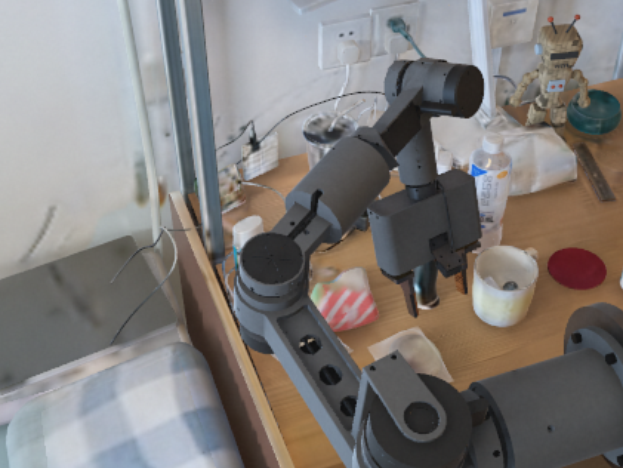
Tell me the distance from the camera to the point at (x=443, y=408). A rough figure will do. Say it as you would aloud.
=> three feet
What depth would a depth sensor at the camera report for the closed laptop at (x=73, y=331)? A rough figure will do. Say it as you would aloud.
=> five feet
The closed laptop at (x=73, y=331) from the point at (x=434, y=421), distance? A rough figure will do. Say it as you would aloud.
=> three feet
the red striped packet at (x=339, y=296) vs the point at (x=471, y=427), which is further away
=> the red striped packet at (x=339, y=296)
